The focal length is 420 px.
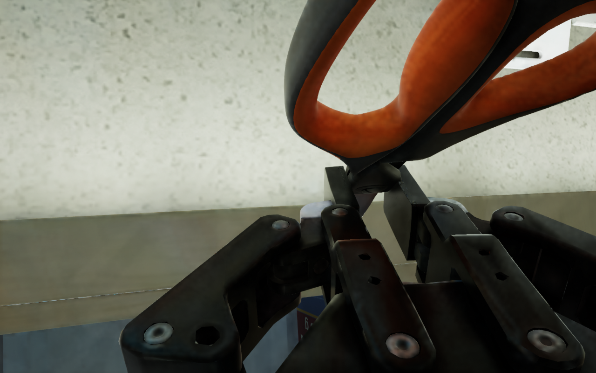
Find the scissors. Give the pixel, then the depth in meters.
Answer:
(457, 53), 0.080 meters

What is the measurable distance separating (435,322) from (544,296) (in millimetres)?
57

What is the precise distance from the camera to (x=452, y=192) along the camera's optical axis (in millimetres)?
690

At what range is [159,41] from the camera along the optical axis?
0.560 metres

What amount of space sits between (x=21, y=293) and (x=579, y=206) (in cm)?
43.4

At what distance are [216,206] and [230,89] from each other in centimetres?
16.4

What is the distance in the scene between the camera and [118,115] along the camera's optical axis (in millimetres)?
538

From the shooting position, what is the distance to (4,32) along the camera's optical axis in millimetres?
505

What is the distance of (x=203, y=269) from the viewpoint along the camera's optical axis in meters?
0.102

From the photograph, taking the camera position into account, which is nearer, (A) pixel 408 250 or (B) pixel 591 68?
(B) pixel 591 68

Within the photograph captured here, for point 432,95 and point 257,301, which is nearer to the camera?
point 432,95

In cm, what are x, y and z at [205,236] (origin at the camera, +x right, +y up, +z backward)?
(-6.4, -3.4, -28.9)

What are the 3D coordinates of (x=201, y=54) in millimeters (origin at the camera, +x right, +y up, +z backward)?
(-131, 180, -577)

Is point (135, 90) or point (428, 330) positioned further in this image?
point (135, 90)

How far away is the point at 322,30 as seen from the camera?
7.5cm

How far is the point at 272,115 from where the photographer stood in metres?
0.602

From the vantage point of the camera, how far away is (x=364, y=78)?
65.3 cm

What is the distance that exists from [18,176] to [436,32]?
1.803ft
